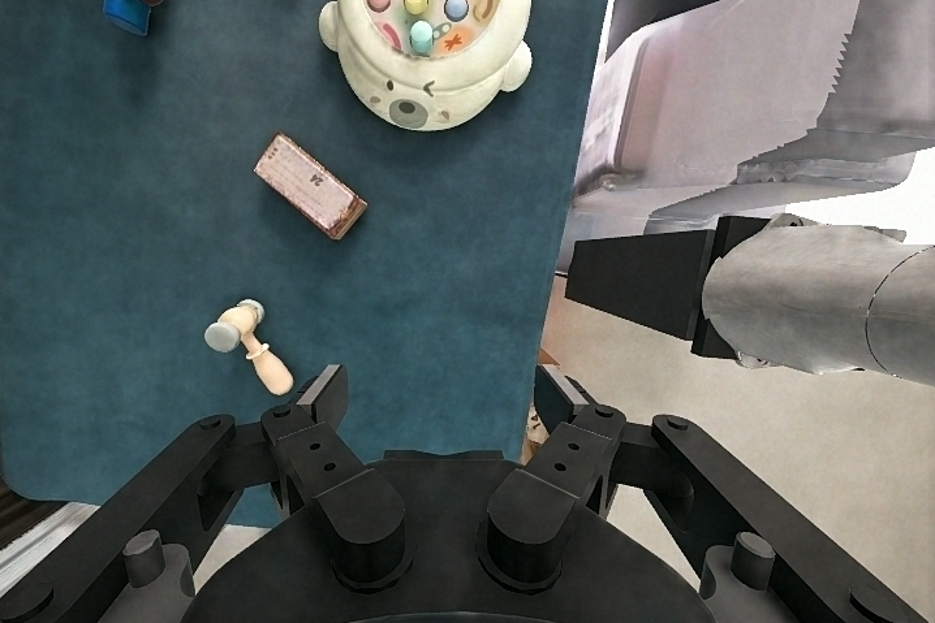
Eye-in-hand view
For alignment with the mallet near (268,364), is a rightward move of the end effector required?
nope
In the wrist camera image, does the gripper need to move up or down to point straight at the point at (462,73)?
up
Shift the hand to face the point at (248,230): how much over and up or down?
left by 23.3 cm; up by 7.2 cm
What distance is the point at (492,156) from the robot's fingertips?
31.4 cm
Should the jaws be shifted right to match up with the point at (462,73)?
yep
Compute the distance along the gripper's forward axis from the finger tips to the mallet near (268,364).
21.9 cm
